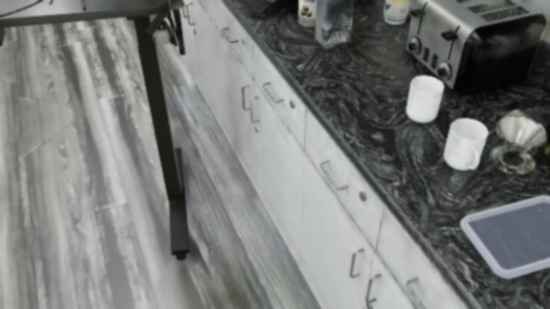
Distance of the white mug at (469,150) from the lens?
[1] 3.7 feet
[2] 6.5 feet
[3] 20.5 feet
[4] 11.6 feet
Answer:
1
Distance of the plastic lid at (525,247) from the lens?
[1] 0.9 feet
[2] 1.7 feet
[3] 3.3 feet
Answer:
3
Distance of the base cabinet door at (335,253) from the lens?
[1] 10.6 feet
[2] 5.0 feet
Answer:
2
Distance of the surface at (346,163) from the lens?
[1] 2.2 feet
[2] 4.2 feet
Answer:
2
